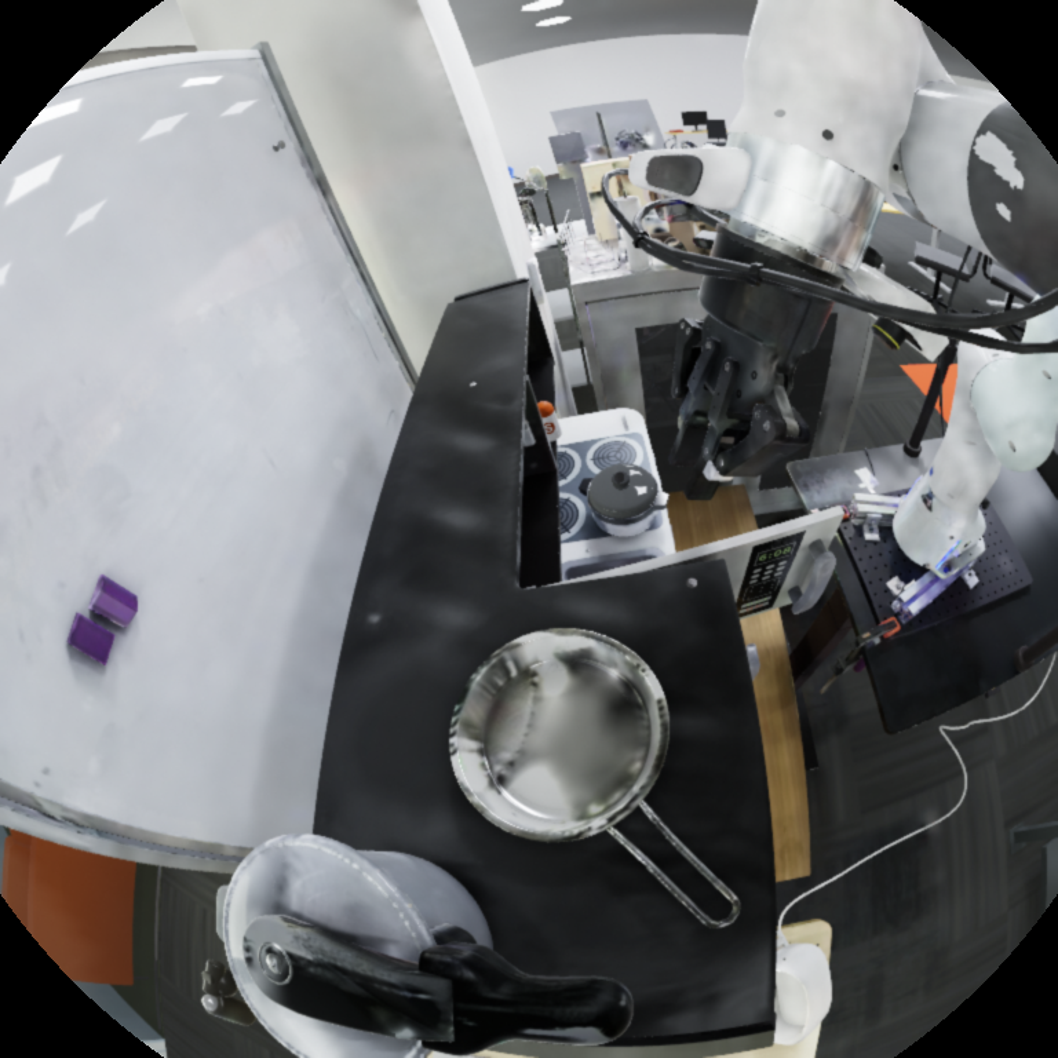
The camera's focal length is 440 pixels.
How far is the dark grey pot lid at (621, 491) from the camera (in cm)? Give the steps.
True span ≈ 11.7 cm
Endpoints: (588, 491), (658, 491)
Span in the image = 658 − 588 = 70 px
Distance = focal length × true span / span in the image = 440 × 11.7 / 70 = 73.5 cm
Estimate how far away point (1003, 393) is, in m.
0.289
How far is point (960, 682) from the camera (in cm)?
47.0
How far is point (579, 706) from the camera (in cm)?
24.8
